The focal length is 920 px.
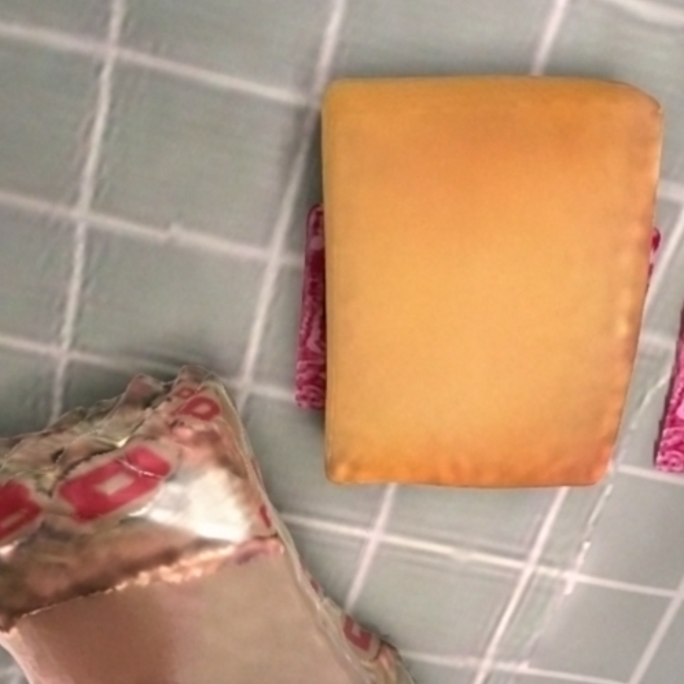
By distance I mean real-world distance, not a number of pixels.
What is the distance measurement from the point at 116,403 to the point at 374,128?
0.102 meters

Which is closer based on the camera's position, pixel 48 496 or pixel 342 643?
pixel 48 496

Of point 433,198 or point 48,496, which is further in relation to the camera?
point 48,496

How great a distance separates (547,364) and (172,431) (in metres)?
0.087

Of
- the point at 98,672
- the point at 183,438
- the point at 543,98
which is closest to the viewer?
the point at 543,98

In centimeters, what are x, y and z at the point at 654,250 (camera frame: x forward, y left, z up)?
(22.8, -7.7, 2.2)

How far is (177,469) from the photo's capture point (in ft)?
0.696

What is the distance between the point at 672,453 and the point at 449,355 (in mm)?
86

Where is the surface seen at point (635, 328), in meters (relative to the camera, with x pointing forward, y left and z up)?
(0.206, -0.065, 0.003)

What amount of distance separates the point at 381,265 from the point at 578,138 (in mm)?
48

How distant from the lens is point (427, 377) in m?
0.210

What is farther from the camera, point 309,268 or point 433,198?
point 309,268

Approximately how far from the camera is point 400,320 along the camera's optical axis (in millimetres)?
202

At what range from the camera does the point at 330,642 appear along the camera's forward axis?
0.240m

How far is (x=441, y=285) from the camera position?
19.8 centimetres

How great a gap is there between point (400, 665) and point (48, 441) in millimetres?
125

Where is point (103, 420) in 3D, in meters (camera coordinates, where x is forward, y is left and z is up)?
(0.229, 0.060, -0.020)

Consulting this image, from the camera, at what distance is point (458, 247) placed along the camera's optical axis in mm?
195

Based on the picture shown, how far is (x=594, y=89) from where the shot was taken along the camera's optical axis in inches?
7.51

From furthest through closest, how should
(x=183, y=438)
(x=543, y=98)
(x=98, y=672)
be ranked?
1. (x=98, y=672)
2. (x=183, y=438)
3. (x=543, y=98)

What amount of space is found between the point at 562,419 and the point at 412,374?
0.039 m

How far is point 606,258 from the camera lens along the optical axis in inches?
7.77

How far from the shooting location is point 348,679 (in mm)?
245
